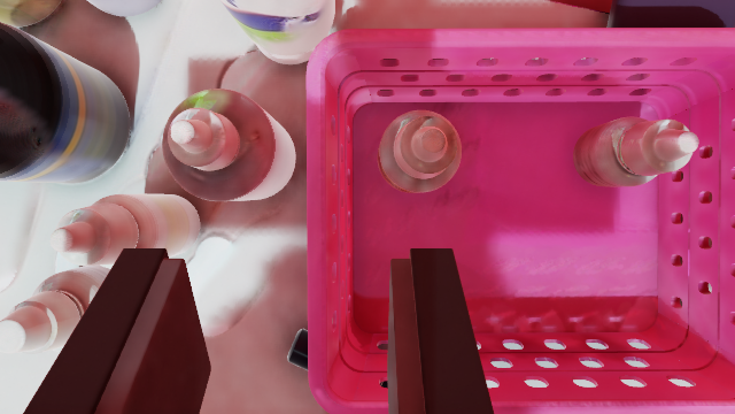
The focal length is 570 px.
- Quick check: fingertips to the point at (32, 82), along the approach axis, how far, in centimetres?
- 9.5 centimetres
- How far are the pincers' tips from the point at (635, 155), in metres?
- 0.142 metres
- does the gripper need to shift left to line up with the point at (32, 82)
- yes
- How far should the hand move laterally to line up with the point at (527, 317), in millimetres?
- 80 millimetres to the right
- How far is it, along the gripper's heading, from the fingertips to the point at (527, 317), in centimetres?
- 10.0 centimetres
